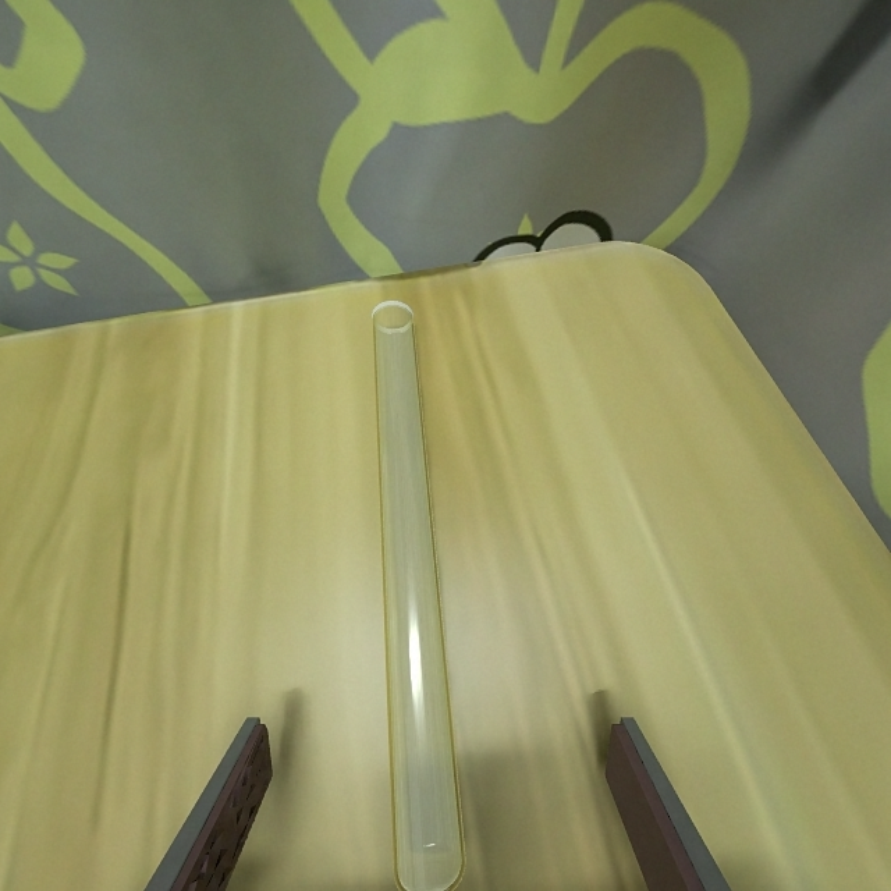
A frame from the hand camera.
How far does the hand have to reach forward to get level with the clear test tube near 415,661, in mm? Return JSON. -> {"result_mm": 11}
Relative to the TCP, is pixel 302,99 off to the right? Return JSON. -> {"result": false}
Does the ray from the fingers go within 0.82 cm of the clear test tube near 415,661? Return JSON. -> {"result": false}
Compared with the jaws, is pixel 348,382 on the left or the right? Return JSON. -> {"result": "left"}
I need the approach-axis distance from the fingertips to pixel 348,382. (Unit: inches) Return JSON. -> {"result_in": 3.7}
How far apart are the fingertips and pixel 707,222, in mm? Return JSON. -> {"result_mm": 253}
